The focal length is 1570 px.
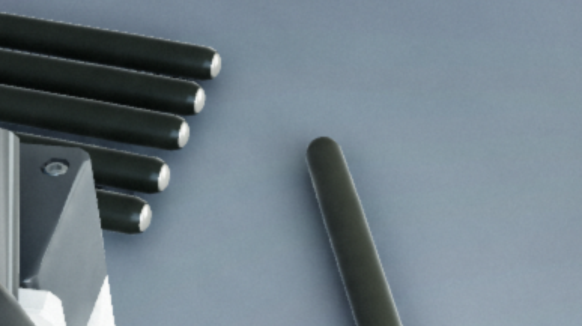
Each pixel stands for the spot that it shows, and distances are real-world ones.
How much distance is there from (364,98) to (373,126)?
0.013m

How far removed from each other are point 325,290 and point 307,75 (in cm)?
8.5

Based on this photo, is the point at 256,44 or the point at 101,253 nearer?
the point at 101,253

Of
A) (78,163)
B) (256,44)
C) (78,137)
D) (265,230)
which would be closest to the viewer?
(78,163)

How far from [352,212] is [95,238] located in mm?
177

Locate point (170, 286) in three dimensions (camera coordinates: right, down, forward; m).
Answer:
(-0.031, 0.032, 0.404)

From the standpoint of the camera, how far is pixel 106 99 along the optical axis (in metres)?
0.450

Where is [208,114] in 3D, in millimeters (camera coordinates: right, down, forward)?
(-24, -14, 452)

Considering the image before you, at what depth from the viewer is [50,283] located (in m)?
0.216

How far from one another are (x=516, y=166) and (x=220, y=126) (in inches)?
3.33

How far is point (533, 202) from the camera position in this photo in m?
0.424

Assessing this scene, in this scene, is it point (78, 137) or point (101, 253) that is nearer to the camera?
point (101, 253)

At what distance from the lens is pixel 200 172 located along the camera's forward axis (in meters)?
0.435

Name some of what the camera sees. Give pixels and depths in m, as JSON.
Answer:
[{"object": "black pen", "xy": [328, 156], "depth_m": 0.423}]

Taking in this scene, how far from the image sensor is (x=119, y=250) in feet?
1.358

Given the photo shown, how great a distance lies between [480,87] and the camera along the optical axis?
459 millimetres

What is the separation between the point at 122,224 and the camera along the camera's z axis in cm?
41.1

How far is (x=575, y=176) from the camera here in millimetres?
431
